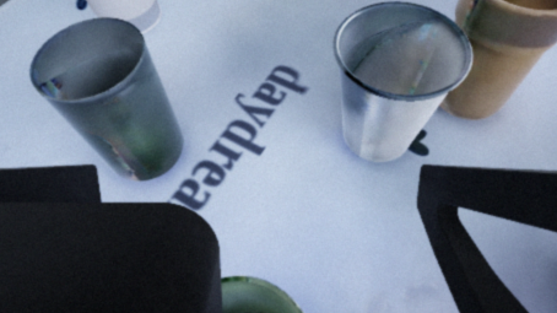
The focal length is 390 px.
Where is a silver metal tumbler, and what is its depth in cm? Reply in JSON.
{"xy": [409, 42], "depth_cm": 28.0}
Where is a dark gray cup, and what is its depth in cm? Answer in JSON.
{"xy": [80, 73], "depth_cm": 27.9}
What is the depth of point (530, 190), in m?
0.072
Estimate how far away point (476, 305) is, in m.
0.090
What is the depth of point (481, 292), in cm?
9.1
